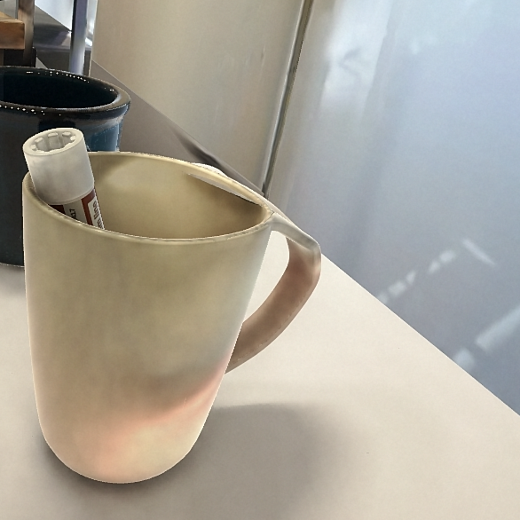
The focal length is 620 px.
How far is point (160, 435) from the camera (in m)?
0.20
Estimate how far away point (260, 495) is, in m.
0.22
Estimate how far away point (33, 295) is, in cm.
19.4
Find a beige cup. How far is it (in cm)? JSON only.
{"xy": [99, 311], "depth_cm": 17.8}
